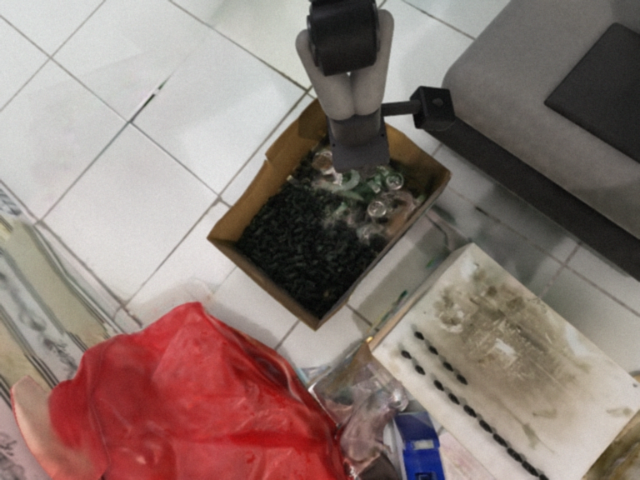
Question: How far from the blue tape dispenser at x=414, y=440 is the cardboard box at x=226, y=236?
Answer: 457 mm

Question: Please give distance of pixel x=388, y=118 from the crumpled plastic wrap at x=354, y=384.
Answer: 529 mm

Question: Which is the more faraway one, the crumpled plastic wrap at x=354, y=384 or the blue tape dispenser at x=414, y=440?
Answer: the crumpled plastic wrap

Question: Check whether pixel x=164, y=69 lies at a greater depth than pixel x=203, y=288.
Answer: yes

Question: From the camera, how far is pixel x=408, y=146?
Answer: 519 mm

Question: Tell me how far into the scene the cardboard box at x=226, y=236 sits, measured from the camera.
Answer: 567 mm

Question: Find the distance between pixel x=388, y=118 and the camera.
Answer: 637 mm

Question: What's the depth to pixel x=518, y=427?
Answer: 420 mm

